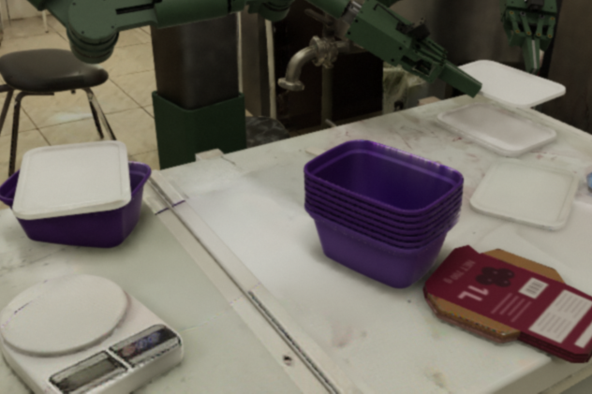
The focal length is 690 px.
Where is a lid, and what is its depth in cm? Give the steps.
Location: (83, 180)
Edge pixels: (17, 185), (129, 173)
Size in the image = √((129 − 17)² + (185 − 173)²) = 113 px
Real size ≈ 13.1 cm
Distance = focal length × real size / size in the image = 690 × 13.1 / 113 = 80.0 cm
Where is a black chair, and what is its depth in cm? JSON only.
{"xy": [37, 79], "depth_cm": 255.4}
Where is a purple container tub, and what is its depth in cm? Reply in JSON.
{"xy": [404, 239], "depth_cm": 73.1}
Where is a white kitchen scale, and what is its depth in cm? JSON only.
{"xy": [107, 351], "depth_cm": 65.6}
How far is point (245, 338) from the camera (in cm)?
71.5
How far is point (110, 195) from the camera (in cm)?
81.5
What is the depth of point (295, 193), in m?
0.985
